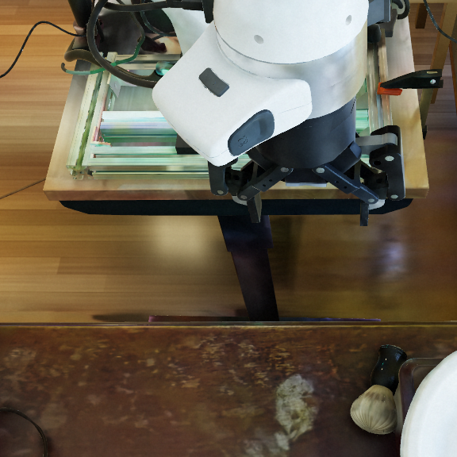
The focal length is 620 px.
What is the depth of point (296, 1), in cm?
29.8
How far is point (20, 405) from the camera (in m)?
0.775
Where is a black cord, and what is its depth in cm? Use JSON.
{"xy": [40, 432], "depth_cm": 75.4}
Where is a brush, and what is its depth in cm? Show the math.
Location: (382, 405)
Edge pixels: (371, 433), (384, 345)
Span in the image = √((384 − 371)² + (433 − 345)²) = 89 px
Physical span ≈ 10.7 cm
Distance from the camera = focal length × physical span / span in the image = 620 × 10.7 / 89 = 74.5 cm
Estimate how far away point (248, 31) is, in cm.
32.3
